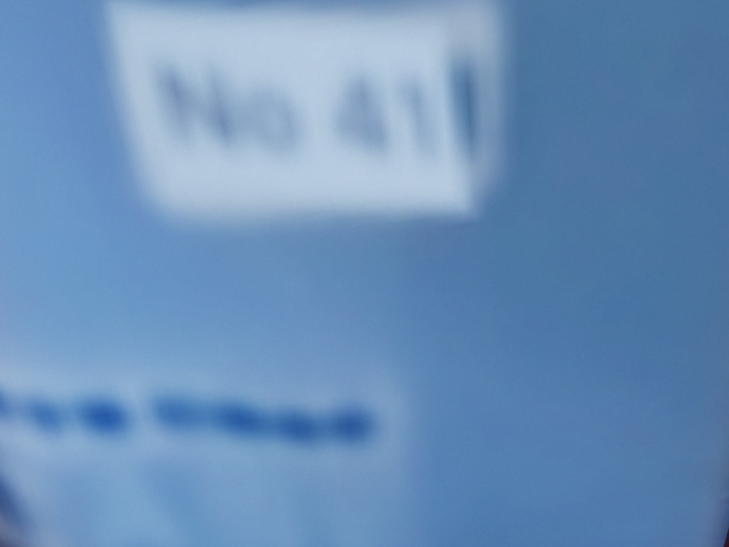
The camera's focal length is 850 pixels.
If you stretched a string from the surface at (148, 487) straight to the surface at (580, 435), how long would it be? Answer in a sentence.
=> The 3D distance between the surface at (148, 487) and the surface at (580, 435) comes to 4.8 cm.
The surface at (239, 355) is how far from the camera? Answer in a sentence.
=> The scene depth at the surface at (239, 355) is 8.7 cm.
From the camera, how far is the surface at (580, 435)? Answer in a sentence.
=> The camera sees the surface at (580, 435) at a depth of 9.3 cm.
distance camera the surface at (176, 464)
Answer in a sentence.
=> The depth of the surface at (176, 464) is 9.3 cm.
